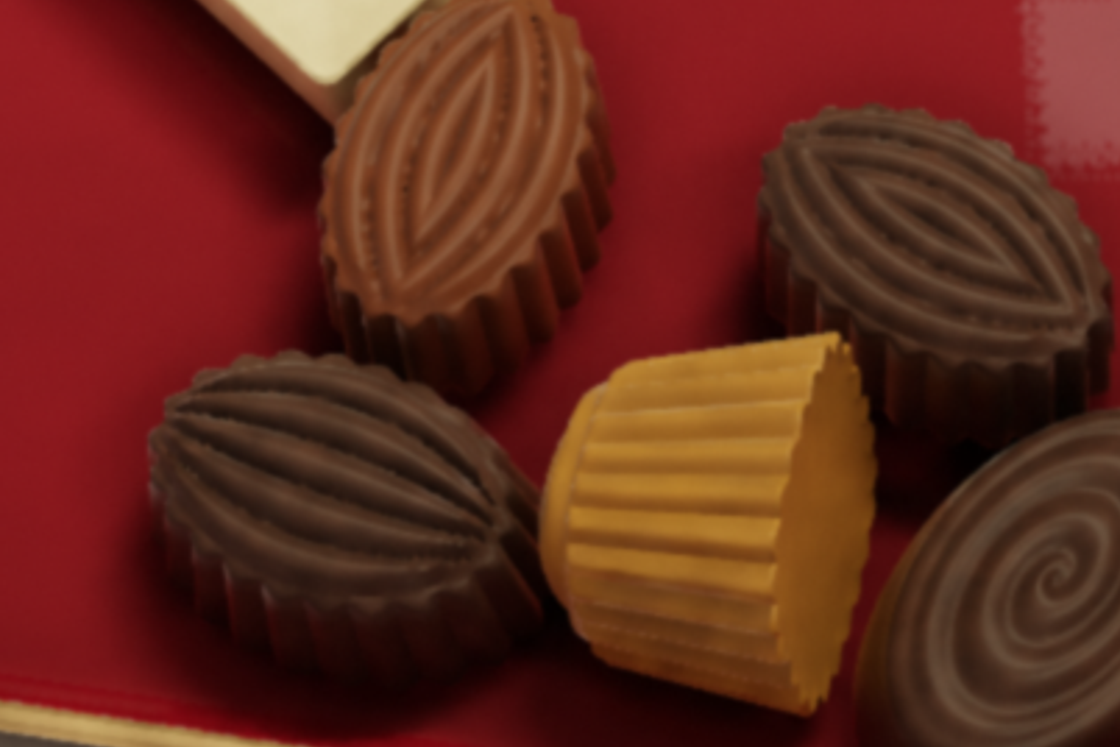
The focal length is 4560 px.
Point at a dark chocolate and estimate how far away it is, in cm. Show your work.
Pixel: (282, 486)
Edge pixels: (351, 362), (351, 684)
Span in the image = 684 − 362 = 322 px
Actual span ≈ 2.8 cm
Depth = focal length × actual span ÷ span in the image = 4560 × 2.8 ÷ 322 = 39.7 cm
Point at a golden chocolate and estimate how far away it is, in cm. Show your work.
Pixel: (667, 570)
Edge pixels: (665, 679), (753, 342)
Span in the image = √((753 − 665)² + (679 − 342)²) = 348 px
Actual span ≈ 2.9 cm
Depth = focal length × actual span ÷ span in the image = 4560 × 2.9 ÷ 348 = 38.0 cm
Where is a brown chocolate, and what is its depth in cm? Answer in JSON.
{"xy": [527, 160], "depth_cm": 38.7}
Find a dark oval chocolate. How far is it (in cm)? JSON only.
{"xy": [945, 347], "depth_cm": 37.9}
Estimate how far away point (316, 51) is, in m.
0.397
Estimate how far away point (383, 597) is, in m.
0.377
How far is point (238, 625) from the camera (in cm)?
38.8
